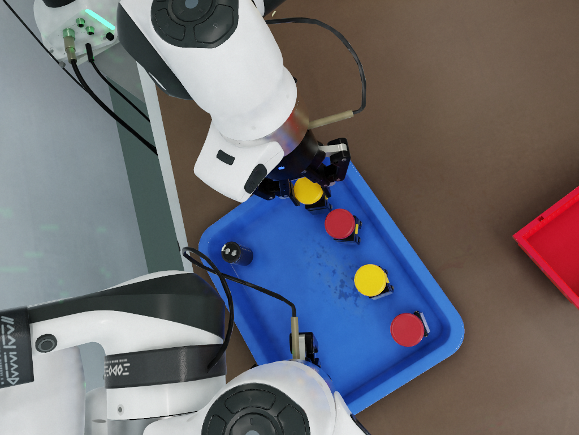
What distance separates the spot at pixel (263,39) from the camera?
~40.7 cm.
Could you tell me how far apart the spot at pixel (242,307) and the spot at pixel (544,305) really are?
~40.0 cm.
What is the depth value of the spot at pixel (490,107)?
~72.0 cm.
